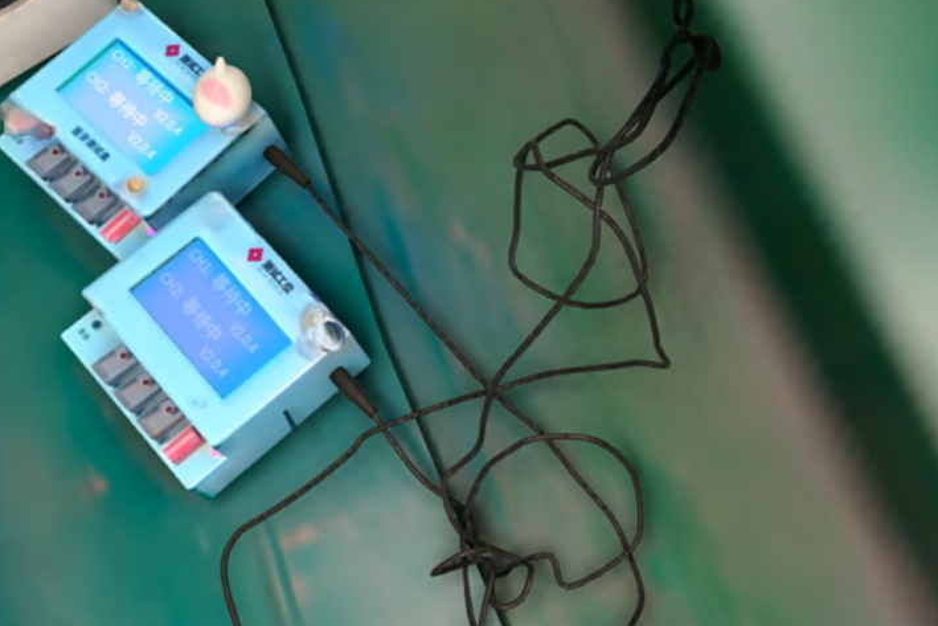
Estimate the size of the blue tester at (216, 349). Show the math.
Actual size ≈ 10.9 cm
Opposite edges: (134, 250), (287, 434)
Size in the image = √((287 - 134)² + (434 - 250)²) = 239 px
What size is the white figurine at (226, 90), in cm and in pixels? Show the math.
Actual size ≈ 2.9 cm
Opposite edges: (201, 120), (242, 73)
Size in the image = √((242 - 201)² + (120 - 73)²) = 62 px
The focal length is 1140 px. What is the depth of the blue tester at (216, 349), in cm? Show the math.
Distance = focal length × actual size / size in the image = 1140 × 10.9 / 239 = 52.0 cm
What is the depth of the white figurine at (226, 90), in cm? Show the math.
Distance = focal length × actual size / size in the image = 1140 × 2.9 / 62 = 53.3 cm
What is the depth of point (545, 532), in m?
0.539
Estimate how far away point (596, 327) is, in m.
0.573
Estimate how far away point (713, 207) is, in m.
0.595
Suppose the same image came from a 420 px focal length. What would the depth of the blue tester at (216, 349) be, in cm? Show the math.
Distance = focal length × actual size / size in the image = 420 × 10.9 / 239 = 19.2 cm
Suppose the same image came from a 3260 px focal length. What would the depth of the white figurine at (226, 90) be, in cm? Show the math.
Distance = focal length × actual size / size in the image = 3260 × 2.9 / 62 = 152.5 cm
